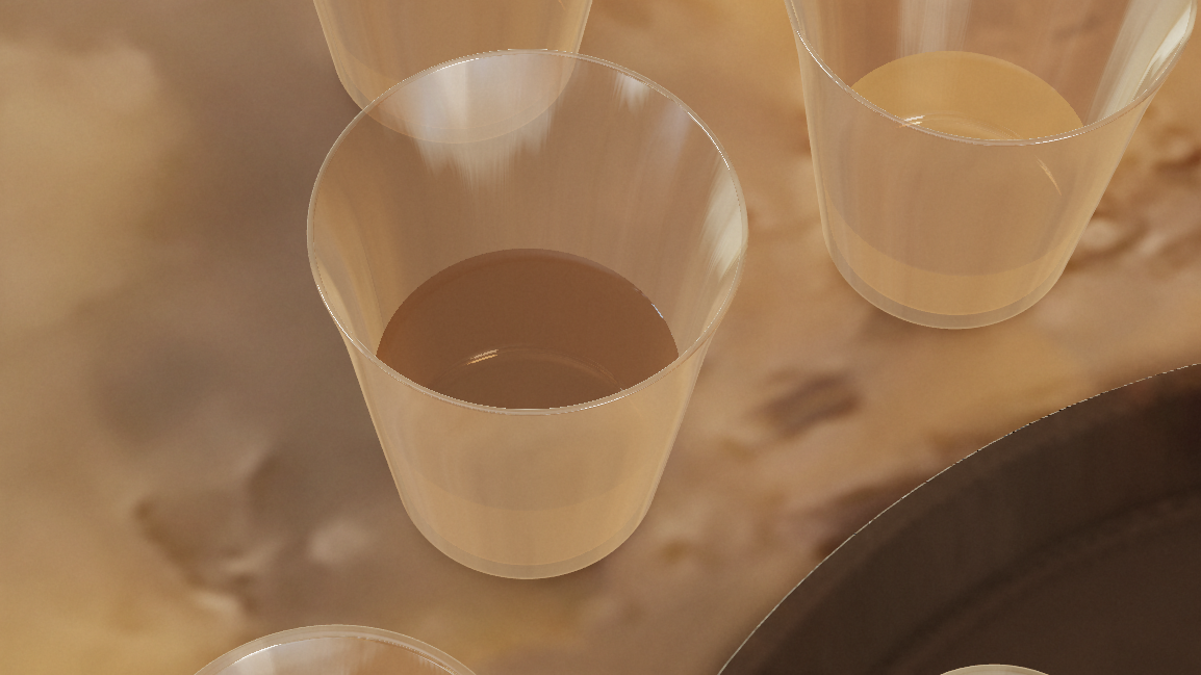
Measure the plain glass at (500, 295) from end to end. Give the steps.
Real size ≈ 9.5 cm
Endpoints: (411, 519), (597, 58)
Apparent size = √((597 − 411)² + (519 − 58)²) = 497 px
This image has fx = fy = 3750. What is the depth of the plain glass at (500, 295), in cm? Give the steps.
Depth = focal length × real size ÷ apparent size = 3750 × 9.5 ÷ 497 = 71.7 cm
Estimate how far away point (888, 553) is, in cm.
69.4
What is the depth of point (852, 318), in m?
0.749
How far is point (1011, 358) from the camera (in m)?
0.745
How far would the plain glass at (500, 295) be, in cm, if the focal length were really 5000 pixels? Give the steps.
Depth = focal length × real size ÷ apparent size = 5000 × 9.5 ÷ 497 = 95.6 cm
